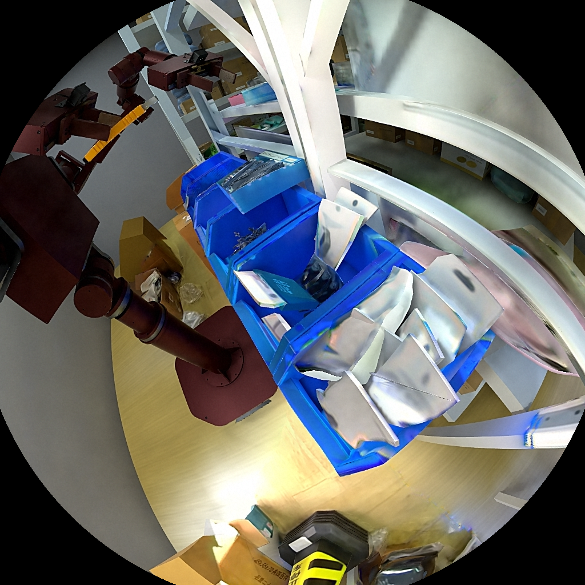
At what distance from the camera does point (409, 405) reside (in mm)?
111

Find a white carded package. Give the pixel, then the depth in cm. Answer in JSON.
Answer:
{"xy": [333, 236], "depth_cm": 23.2}

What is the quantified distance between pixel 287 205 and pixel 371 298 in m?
0.251

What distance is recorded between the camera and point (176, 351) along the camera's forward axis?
664 millimetres

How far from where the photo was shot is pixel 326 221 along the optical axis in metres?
0.237

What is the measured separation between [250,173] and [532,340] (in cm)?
42.1

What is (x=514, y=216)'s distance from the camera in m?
0.364

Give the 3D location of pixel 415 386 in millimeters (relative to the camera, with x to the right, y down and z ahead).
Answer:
(75, 57, 109)

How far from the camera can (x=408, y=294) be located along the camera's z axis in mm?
149

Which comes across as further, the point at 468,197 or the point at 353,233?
the point at 468,197

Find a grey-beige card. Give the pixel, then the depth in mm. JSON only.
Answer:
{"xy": [362, 420], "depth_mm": 117}

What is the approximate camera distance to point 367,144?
711mm

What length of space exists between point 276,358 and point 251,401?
0.786 meters

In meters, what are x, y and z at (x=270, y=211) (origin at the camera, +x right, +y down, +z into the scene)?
(-0.037, -0.139, 0.351)

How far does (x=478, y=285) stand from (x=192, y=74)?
51.3cm

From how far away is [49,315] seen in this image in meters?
0.245

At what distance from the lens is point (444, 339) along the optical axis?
134 millimetres

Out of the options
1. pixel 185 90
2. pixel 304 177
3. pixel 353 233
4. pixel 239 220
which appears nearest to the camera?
pixel 353 233

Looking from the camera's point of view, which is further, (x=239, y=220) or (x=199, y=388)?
(x=199, y=388)
